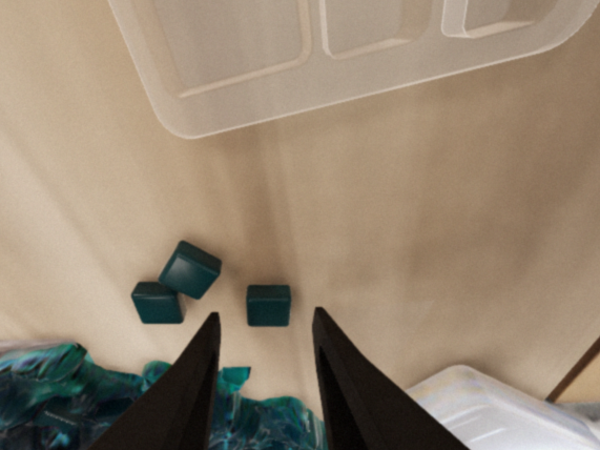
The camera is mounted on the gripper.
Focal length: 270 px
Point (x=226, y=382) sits 2.9 inches from the gripper's fingertips.
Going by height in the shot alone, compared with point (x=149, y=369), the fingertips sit higher.
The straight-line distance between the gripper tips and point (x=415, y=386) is 4.9 inches.
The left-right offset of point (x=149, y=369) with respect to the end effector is 2.7 inches left.
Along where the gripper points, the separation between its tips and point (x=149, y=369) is 0.3 inches.
